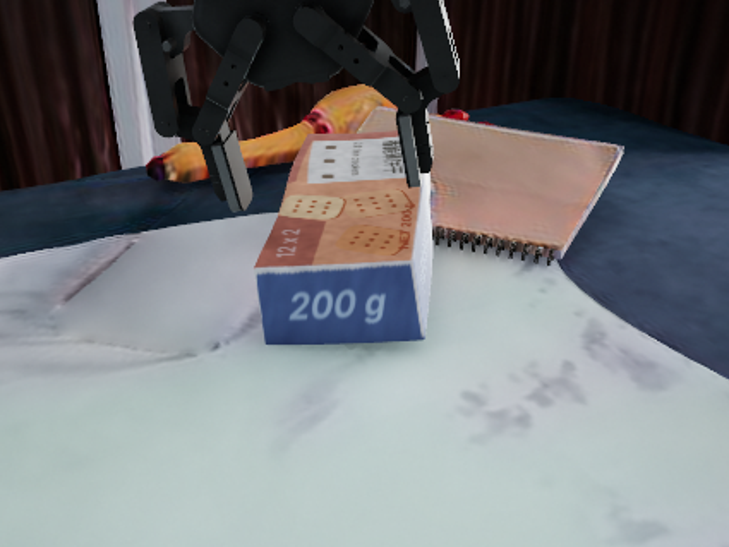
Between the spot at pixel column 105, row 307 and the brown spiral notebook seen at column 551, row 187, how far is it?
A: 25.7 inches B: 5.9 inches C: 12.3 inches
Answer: C
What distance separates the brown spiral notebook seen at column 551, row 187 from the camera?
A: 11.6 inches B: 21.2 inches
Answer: B
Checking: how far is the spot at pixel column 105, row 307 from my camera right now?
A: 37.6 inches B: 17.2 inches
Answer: B
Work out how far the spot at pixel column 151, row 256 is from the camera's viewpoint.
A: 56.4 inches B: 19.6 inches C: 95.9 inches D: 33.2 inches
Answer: B
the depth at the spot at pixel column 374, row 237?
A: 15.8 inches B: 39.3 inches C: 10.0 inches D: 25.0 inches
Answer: A
